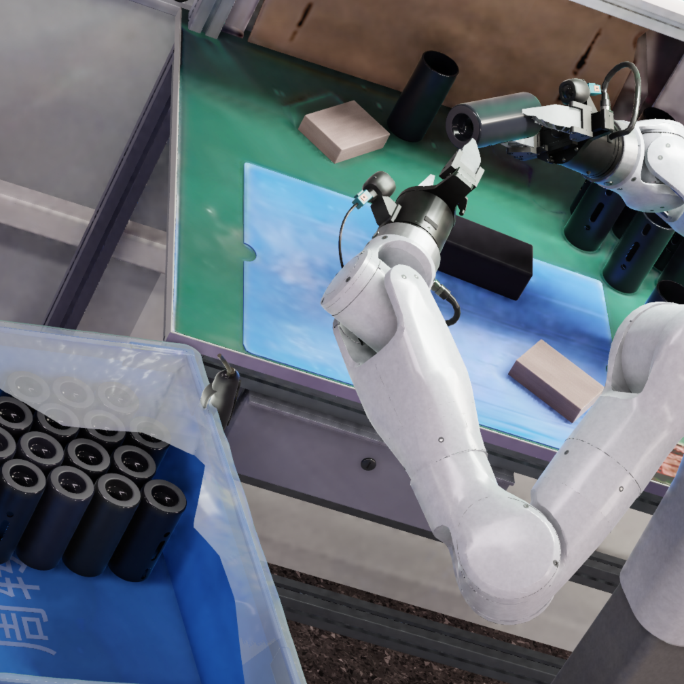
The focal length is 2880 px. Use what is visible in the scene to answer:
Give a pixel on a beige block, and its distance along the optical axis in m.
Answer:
[346, 122], 3.625 m

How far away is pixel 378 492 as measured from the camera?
337.9cm

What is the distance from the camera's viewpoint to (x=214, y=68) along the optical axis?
143.23 inches

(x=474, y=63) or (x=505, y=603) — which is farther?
(x=474, y=63)

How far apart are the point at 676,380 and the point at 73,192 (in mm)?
1281

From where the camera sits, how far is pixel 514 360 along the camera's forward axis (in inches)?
135.24

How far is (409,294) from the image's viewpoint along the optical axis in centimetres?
293.9

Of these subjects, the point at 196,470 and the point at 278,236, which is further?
the point at 278,236

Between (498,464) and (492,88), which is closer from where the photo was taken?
(498,464)

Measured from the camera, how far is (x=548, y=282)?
11.773 feet

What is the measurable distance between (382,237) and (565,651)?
1650 millimetres

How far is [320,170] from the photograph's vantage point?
11.705 ft

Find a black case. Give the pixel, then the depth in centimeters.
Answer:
(474, 250), 348.4 centimeters

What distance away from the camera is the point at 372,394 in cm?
293.8

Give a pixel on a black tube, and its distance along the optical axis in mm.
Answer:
(416, 98), 3658 mm

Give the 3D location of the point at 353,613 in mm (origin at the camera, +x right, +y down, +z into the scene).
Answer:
(16, 377, 4012)

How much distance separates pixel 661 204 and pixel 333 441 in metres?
0.480

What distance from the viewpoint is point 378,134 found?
143.12 inches

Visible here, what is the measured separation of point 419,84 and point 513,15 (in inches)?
6.87

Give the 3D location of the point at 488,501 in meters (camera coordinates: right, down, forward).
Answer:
(0.145, 0.158, 2.855)
